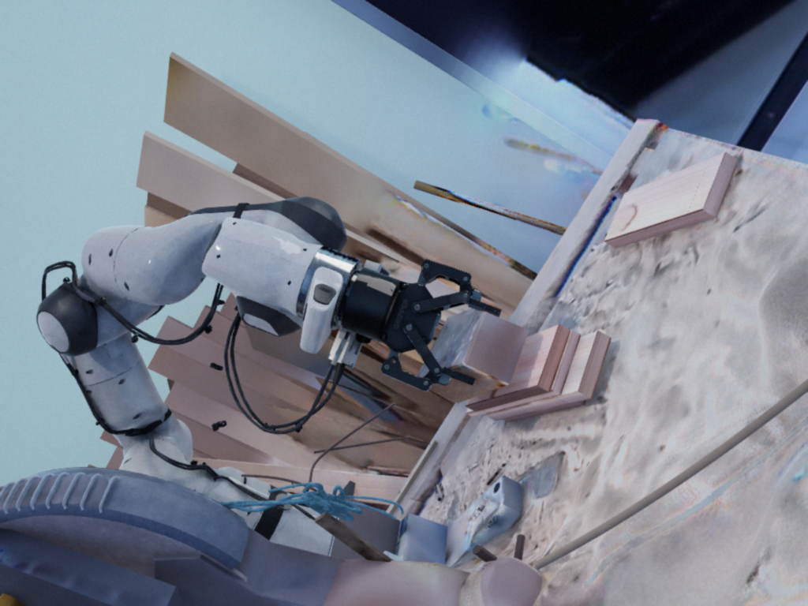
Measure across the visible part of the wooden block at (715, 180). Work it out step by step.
Real size ≈ 7.9 cm
Edges: (699, 222), (727, 152)
Apparent size = sqrt((727 - 699)^2 + (222 - 152)^2) = 75 px
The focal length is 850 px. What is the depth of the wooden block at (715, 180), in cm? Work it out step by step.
Depth = focal length * real size / apparent size = 850 * 7.9 / 75 = 89.5 cm
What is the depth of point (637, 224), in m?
1.018
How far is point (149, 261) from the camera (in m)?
1.156
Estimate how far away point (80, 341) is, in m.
1.251
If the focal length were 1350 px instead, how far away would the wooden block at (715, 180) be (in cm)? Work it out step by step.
Depth = focal length * real size / apparent size = 1350 * 7.9 / 75 = 142.2 cm
